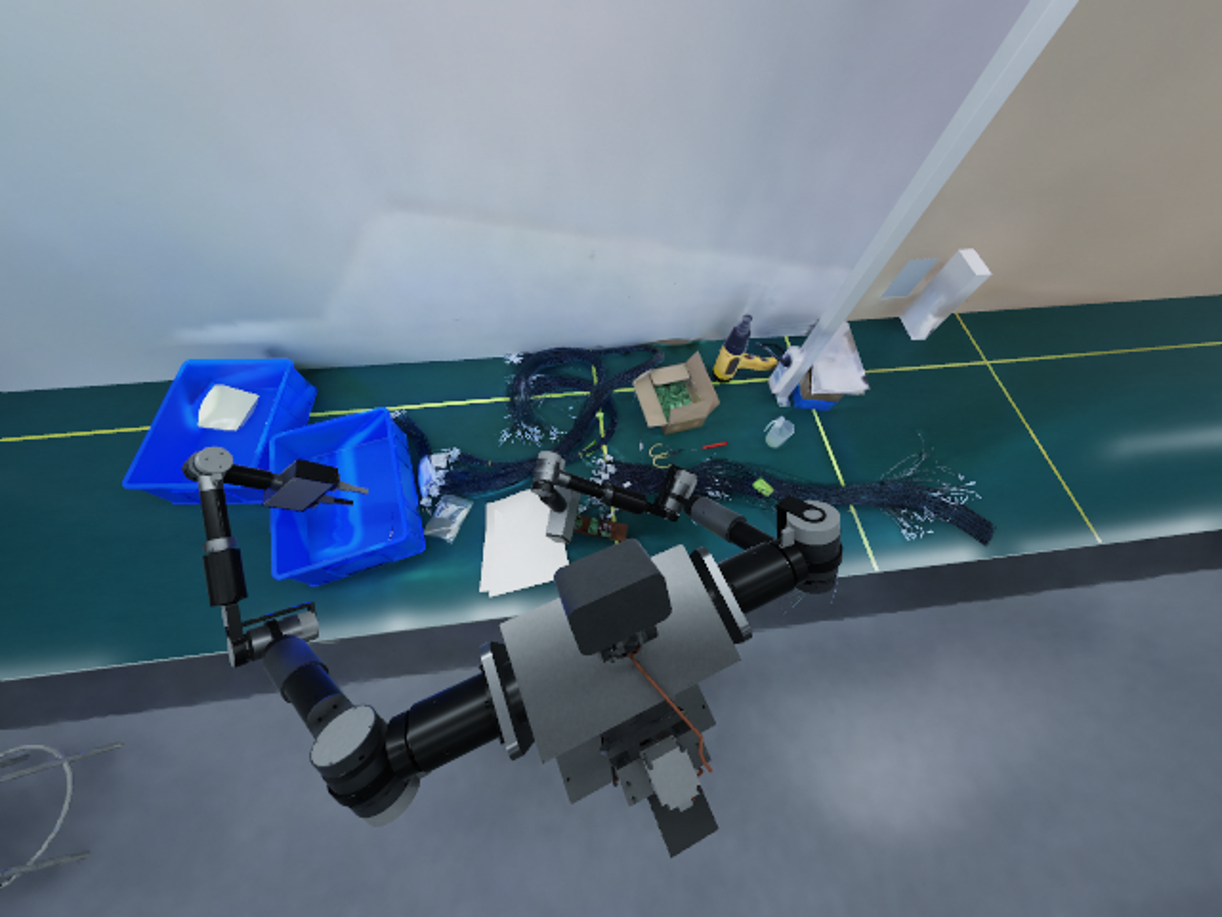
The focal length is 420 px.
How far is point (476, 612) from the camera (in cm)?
113.0
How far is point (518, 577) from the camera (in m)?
1.168
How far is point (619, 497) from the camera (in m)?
0.998
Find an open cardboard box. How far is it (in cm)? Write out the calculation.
Pixel: (694, 417)
Opposite edges: (643, 411), (711, 384)
Apparent span = √((711 - 643)² + (411 - 384)²) = 73 px
True span ≈ 23.2 cm
Depth = focal length · true span / apparent span = 420 · 23.2 / 73 = 133.5 cm
